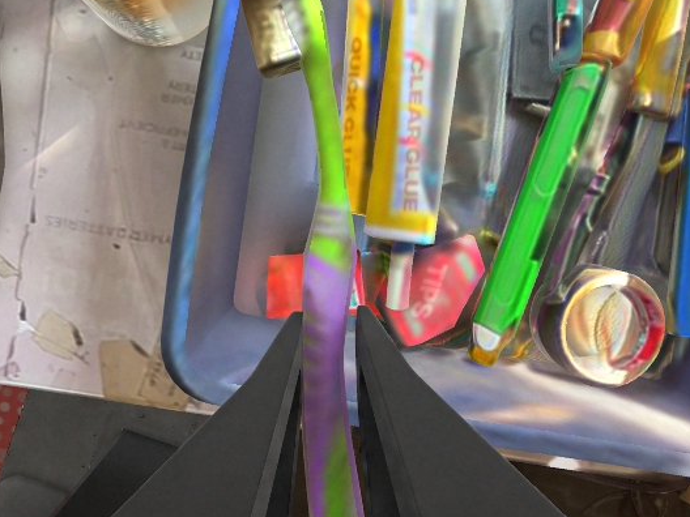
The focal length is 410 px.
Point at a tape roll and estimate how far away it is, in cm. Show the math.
Pixel: (648, 315)
Edge pixels: (580, 381), (612, 268)
Size in pixels = √((612 - 580)² + (381 - 268)²) = 117 px
Actual size ≈ 5.5 cm
Depth = focal length · actual size / size in pixels = 410 · 5.5 / 117 = 19.3 cm
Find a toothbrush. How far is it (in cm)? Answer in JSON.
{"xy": [297, 35], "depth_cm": 10.3}
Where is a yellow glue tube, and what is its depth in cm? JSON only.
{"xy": [357, 41], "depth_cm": 17.7}
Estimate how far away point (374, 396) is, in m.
0.077
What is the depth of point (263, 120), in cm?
19.9
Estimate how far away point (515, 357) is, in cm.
20.9
